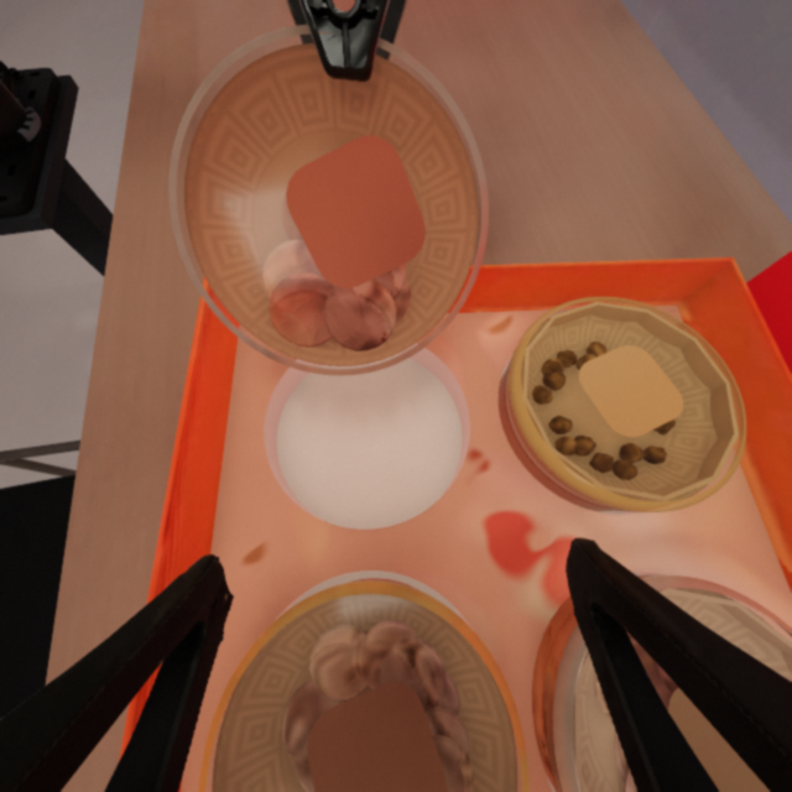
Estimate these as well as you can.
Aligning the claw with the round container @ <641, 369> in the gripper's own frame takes 4.9 in to the right and 0.4 in up.
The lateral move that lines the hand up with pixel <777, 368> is 7.3 in to the right.
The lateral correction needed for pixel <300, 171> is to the left.
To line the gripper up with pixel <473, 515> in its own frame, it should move 1.6 in to the right and 2.1 in down.
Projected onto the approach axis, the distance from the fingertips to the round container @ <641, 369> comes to 3.8 in.
